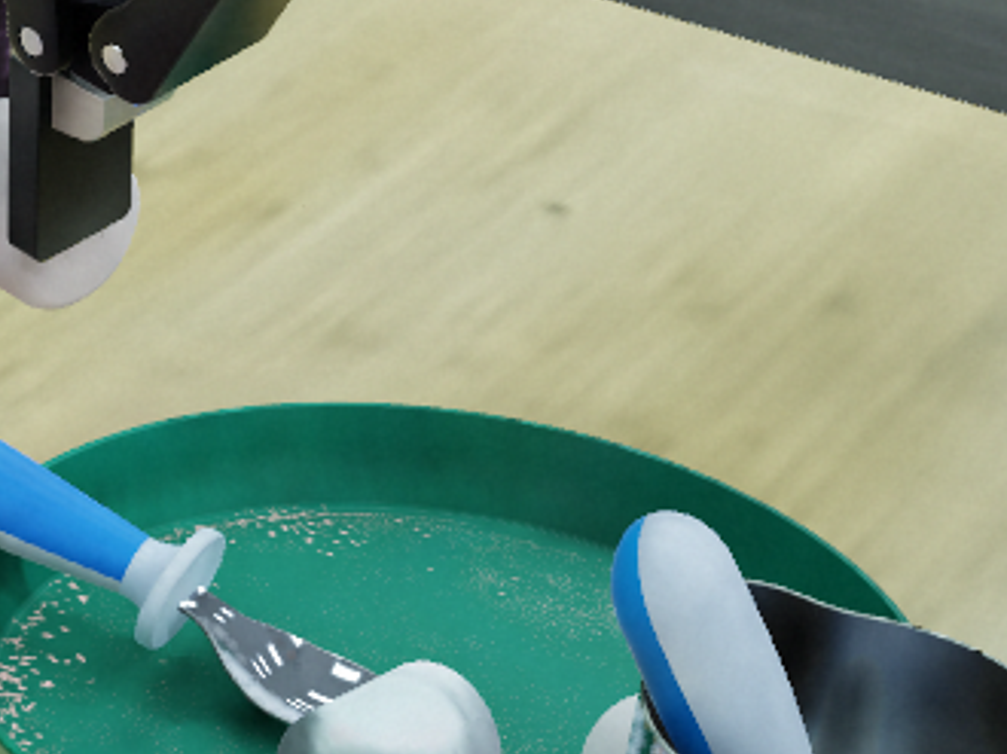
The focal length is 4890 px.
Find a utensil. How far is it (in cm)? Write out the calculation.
Position in the image: (660, 618)
Opposite edges: (656, 709), (777, 655)
Size in the image = sqrt((777 - 656)^2 + (709 - 655)^2) = 133 px
Real size ≈ 2.1 cm
Distance from the camera = focal length * real size / size in the image = 4890 * 2.1 / 133 = 77.2 cm
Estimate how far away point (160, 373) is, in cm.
103.1
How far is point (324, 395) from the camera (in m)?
1.029
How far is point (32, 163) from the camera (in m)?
0.763
